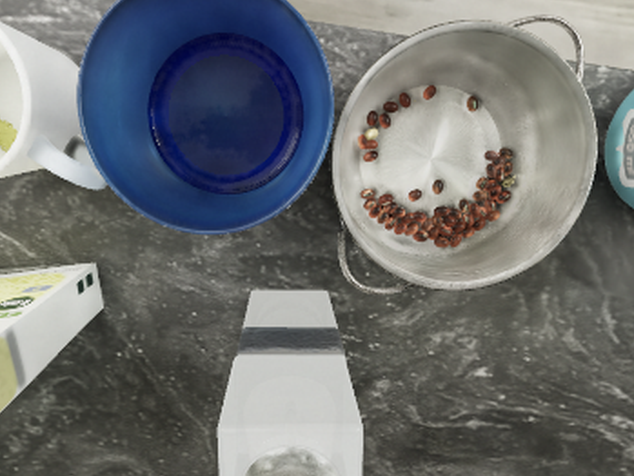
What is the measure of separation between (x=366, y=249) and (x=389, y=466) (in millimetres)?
170

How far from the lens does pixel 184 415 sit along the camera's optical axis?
1.036 ft

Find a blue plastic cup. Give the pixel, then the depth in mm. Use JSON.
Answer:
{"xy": [202, 102], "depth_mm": 223}

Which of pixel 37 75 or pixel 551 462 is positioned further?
pixel 551 462

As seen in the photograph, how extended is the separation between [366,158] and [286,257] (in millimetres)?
73

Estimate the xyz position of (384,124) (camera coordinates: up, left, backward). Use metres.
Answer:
(0.061, -0.036, -0.283)

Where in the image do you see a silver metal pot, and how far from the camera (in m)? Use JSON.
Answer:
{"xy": [536, 93], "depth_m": 0.267}

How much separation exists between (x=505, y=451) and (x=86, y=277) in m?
0.283

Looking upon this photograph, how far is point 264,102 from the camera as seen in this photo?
0.224 metres

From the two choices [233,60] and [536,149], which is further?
[536,149]

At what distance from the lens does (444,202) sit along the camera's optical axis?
0.298m

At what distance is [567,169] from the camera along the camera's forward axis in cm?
25.8

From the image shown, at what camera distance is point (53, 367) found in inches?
12.00

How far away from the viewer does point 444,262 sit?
0.286m

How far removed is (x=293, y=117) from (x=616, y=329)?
0.796ft

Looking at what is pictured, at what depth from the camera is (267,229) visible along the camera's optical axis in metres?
0.297

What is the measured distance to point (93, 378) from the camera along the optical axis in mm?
308

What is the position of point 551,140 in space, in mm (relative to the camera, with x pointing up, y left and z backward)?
(49, -119, -272)
